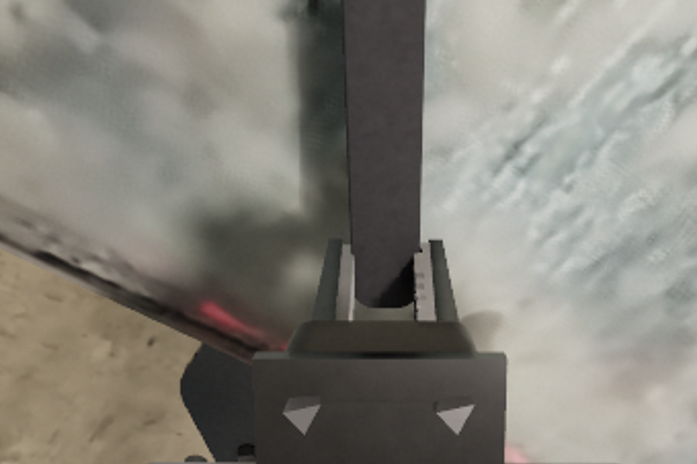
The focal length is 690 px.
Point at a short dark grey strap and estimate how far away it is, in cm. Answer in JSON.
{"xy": [380, 245], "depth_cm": 16.8}
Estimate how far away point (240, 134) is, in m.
0.214
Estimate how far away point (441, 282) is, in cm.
16.0
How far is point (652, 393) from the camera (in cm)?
27.3
